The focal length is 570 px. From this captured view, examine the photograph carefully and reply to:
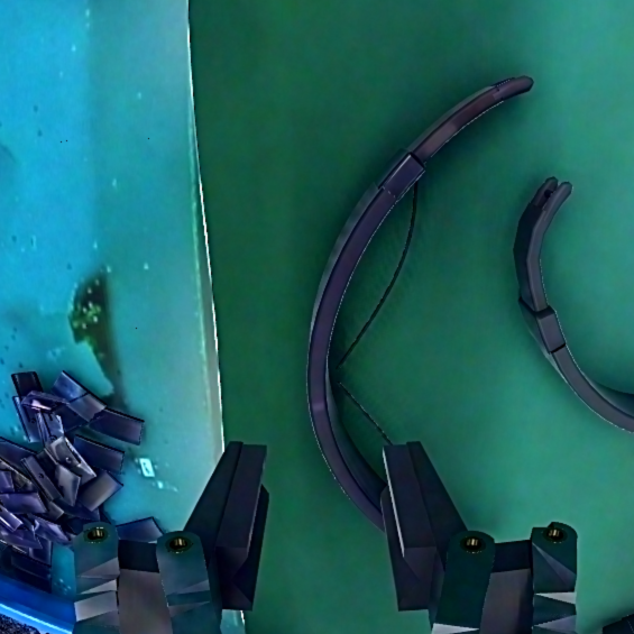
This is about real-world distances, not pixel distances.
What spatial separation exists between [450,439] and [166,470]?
0.145 metres

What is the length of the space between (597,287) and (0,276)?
11.27 inches

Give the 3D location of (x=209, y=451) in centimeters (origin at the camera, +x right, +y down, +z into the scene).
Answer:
(-5.4, 6.8, 28.0)

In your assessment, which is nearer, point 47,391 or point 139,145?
point 139,145

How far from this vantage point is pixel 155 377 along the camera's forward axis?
266 millimetres

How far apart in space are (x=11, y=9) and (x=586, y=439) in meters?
0.353

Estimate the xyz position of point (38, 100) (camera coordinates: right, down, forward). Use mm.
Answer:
(-125, -93, 221)

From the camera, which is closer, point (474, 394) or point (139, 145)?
point (139, 145)

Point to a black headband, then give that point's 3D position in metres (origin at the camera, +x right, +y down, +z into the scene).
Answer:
[343,471], at (0.011, 0.067, 0.243)

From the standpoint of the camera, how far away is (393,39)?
212 millimetres

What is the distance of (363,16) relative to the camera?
209 millimetres

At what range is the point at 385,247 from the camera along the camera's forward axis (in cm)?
24.3

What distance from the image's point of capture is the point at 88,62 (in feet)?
0.706

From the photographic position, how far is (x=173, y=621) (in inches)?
3.78

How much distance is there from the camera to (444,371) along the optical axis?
10.36 inches

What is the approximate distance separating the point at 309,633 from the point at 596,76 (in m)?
0.351

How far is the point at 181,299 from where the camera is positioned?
25.2 cm

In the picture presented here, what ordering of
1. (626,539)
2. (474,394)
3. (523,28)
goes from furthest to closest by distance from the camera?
(626,539) → (474,394) → (523,28)
